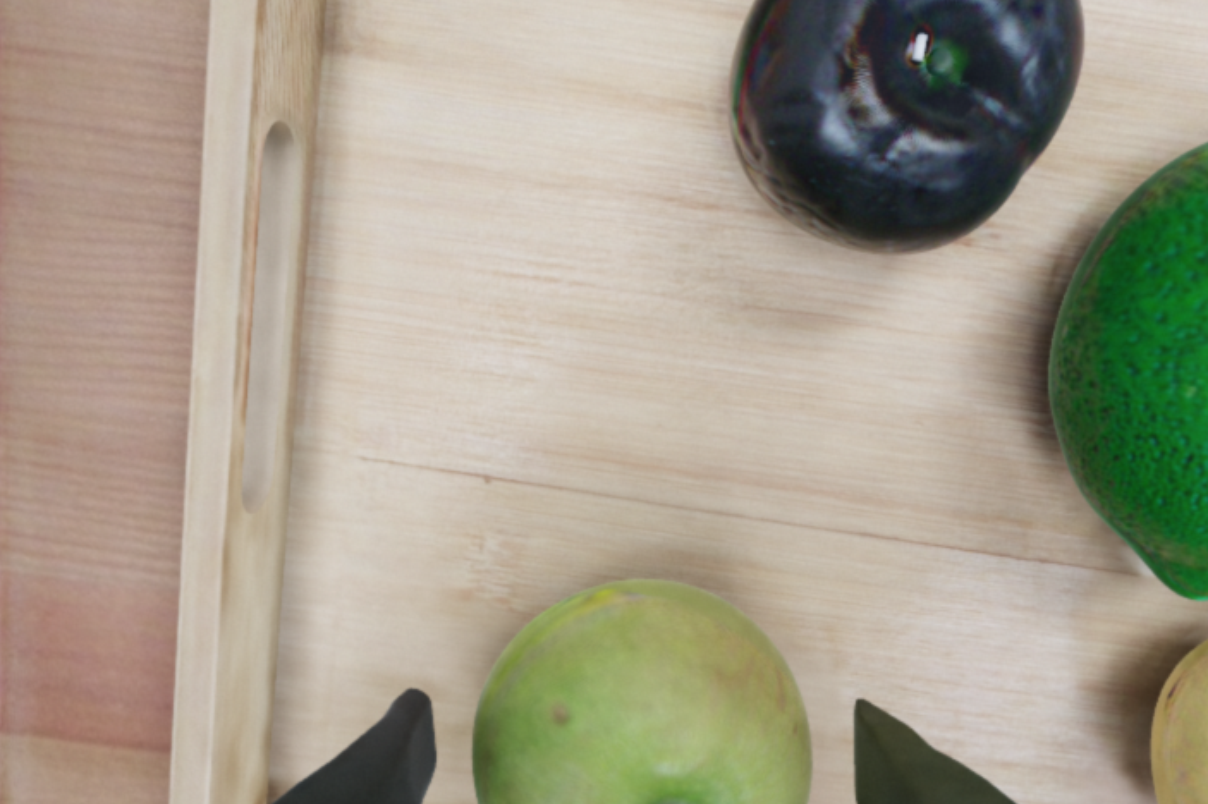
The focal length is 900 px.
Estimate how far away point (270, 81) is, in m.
0.171
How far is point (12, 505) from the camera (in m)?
0.217
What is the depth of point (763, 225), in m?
0.201
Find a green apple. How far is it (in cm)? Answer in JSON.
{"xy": [598, 782], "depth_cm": 15.7}
